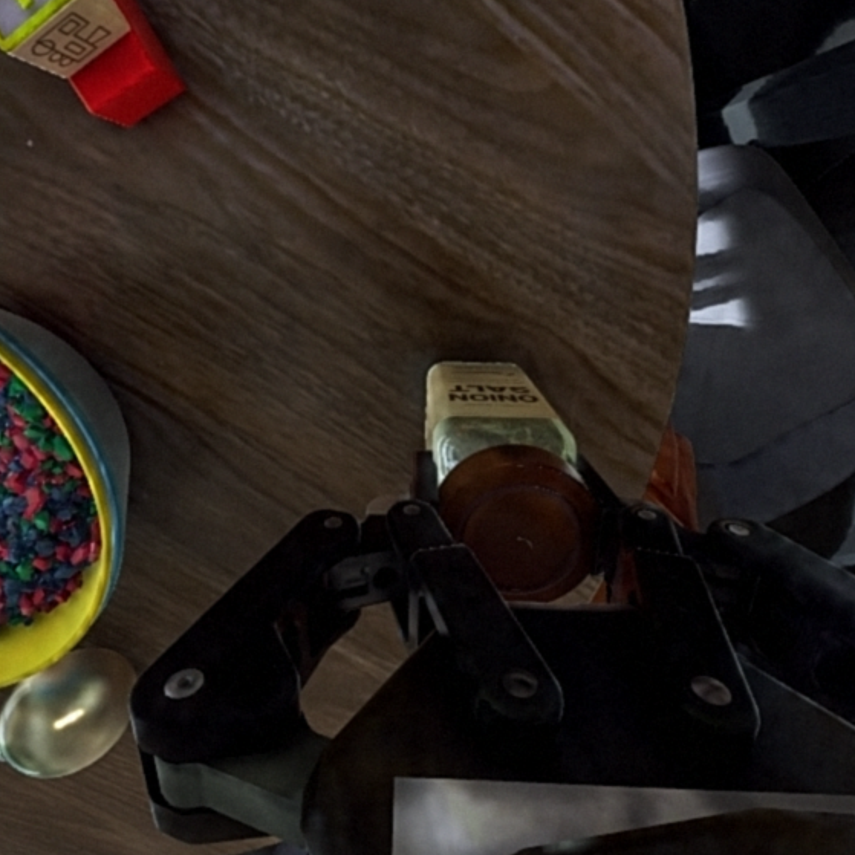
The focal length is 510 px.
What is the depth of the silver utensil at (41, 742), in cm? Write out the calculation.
Real size: about 5.1 cm
Endpoints: (12, 689), (60, 776)
Apparent size = sqrt((60 - 12)^2 + (776 - 689)^2) = 99 px
Distance from the camera = focal length * real size / apparent size = 510 * 5.1 / 99 = 26.3 cm
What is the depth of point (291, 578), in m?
0.10
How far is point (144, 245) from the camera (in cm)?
22.0
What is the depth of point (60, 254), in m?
0.22
